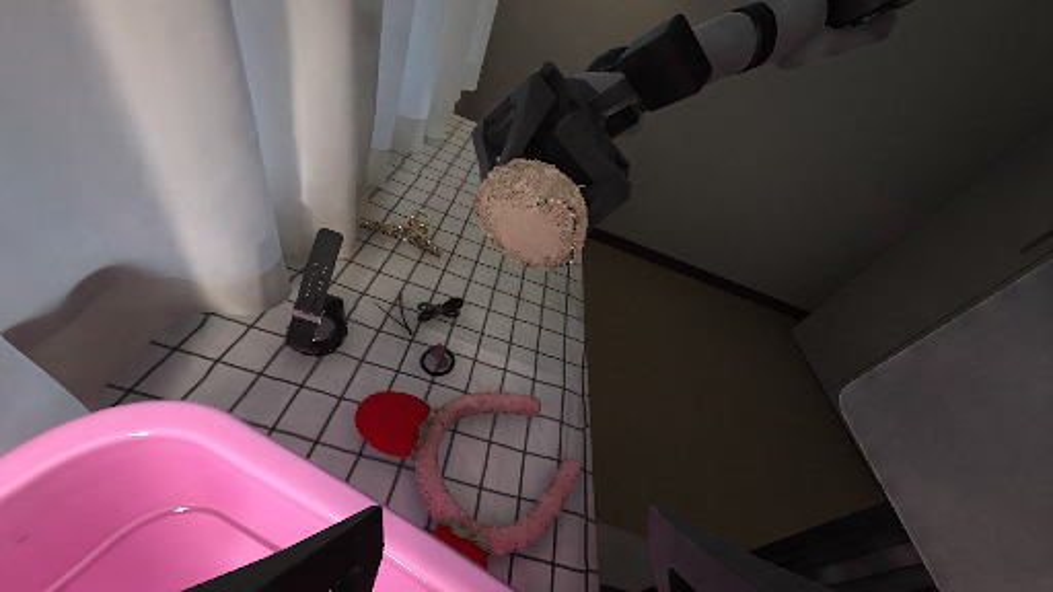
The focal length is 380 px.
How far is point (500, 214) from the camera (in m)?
0.229
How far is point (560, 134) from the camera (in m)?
0.269
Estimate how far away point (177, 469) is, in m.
0.169
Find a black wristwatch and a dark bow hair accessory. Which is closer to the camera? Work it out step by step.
Black wristwatch: at (309, 336), depth ≈ 36.7 cm
Dark bow hair accessory: at (451, 303), depth ≈ 51.4 cm
Comparison: 36.7 < 51.4
Answer: black wristwatch
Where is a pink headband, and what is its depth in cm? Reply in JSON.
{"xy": [400, 416], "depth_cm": 34.6}
